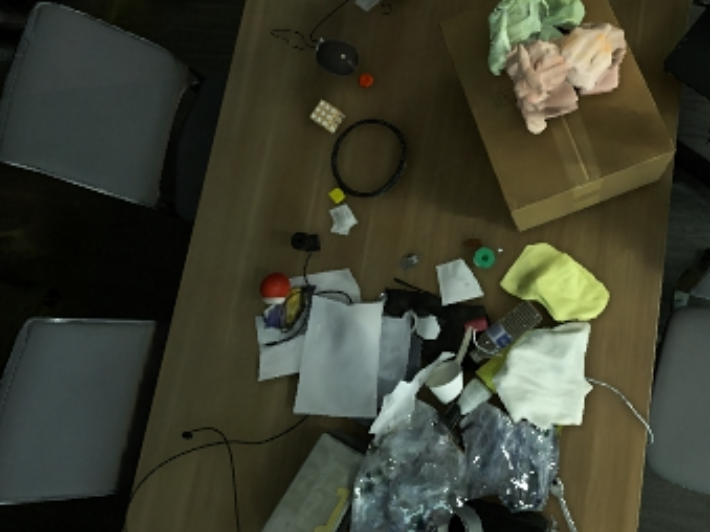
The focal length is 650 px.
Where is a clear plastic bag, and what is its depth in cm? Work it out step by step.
Position in the image: (516, 451)
Edge pixels: (465, 447), (556, 474)
Apparent size = sqrt((556 - 465)^2 + (474 - 447)^2) = 95 px
True size ≈ 21.3 cm
Depth = focal length * true size / apparent size = 650 * 21.3 / 95 = 145.7 cm
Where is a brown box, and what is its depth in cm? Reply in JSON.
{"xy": [625, 135], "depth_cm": 131.0}
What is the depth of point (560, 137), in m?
1.334
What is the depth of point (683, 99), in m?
2.254
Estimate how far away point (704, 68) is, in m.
1.464
